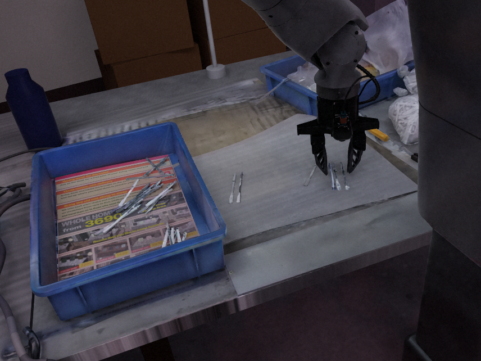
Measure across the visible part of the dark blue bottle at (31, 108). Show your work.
Physical size ≈ 8.4 cm
Edge pixels: (13, 116), (48, 102)
Size in pixels = √((48 - 13)² + (116 - 102)²) = 38 px
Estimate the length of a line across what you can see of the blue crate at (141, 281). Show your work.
Physical size ≈ 28.7 cm
Edge pixels: (29, 241), (209, 194)
Size in pixels = √((209 - 29)² + (241 - 194)²) = 186 px
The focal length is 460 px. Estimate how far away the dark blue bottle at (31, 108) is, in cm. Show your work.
Depth = focal length × physical size / size in pixels = 460 × 8.4 / 38 = 101.7 cm
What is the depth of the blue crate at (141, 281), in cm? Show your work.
Depth = focal length × physical size / size in pixels = 460 × 28.7 / 186 = 71.0 cm
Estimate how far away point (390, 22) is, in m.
1.265
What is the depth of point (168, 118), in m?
1.209
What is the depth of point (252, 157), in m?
1.005
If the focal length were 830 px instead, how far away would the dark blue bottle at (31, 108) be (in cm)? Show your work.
Depth = focal length × physical size / size in pixels = 830 × 8.4 / 38 = 183.5 cm
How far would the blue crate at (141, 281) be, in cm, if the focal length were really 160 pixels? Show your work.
Depth = focal length × physical size / size in pixels = 160 × 28.7 / 186 = 24.7 cm
